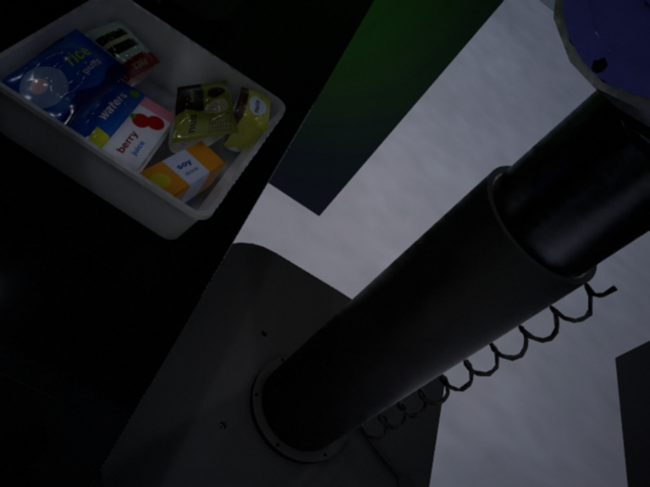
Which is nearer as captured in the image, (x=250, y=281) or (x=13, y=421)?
(x=13, y=421)

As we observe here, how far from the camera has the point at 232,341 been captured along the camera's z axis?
3.491ft

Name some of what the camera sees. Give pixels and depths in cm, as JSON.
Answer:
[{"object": "small yellow-green snack bag", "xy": [256, 105], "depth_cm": 79.9}]

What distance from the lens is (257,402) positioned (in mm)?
1008

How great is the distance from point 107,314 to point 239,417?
435mm

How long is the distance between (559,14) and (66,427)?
534 millimetres

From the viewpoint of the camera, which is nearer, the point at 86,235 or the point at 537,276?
the point at 537,276

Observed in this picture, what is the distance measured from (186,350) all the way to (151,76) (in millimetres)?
447

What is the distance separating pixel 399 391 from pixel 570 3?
28.38 inches

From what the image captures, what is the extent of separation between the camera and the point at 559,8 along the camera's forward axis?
0.511 ft

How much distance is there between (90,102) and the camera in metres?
0.677

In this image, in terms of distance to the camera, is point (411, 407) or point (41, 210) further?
point (411, 407)

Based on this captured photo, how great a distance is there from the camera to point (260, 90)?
2.702 feet

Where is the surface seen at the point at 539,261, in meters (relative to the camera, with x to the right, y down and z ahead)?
(0.220, 0.019, 0.614)

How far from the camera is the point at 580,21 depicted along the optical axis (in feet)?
0.495

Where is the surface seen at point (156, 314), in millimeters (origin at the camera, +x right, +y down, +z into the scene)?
(-182, 76, 649)

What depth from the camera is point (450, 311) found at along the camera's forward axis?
0.687 m

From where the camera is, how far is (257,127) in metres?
0.788
